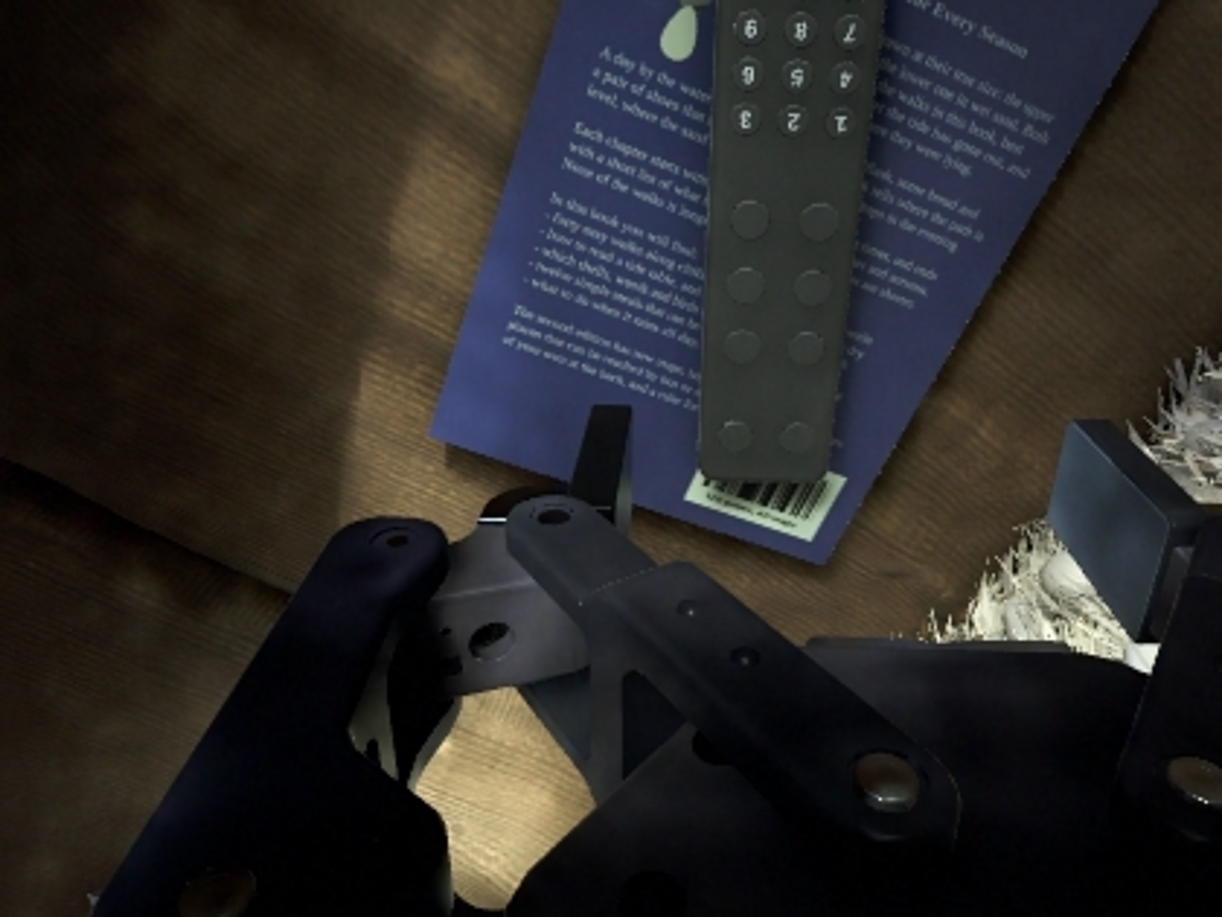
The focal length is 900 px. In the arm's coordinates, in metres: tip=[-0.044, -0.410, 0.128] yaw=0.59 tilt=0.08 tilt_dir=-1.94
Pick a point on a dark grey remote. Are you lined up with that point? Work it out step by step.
Dark grey remote: pixel (769, 356)
Where the gripper would land: (810, 270)
Gap right in the picture ≈ -0.010 m
Gap up in the picture ≈ -0.028 m
Picture right, in the arm's axes = (cos(yaw), sin(yaw)) = (cos(0.59), sin(0.59)) = (0.831, 0.556)
Picture up, in the arm's axes = (-sin(yaw), cos(yaw)) = (-0.556, 0.831)
Move = gap right × picture right + gap up × picture up = -0.010 × (0.831, 0.556) + (-0.028) × (-0.556, 0.831) = (0.007, -0.029) m
New position = tip + move = (-0.044, -0.410) + (0.007, -0.029) = (-0.037, -0.439) m
Distance to move = √(0.007² + (-0.029)²) = 0.030 m
Lined up (within 0.02 m)? 0.030 ≥ 0.02, so no
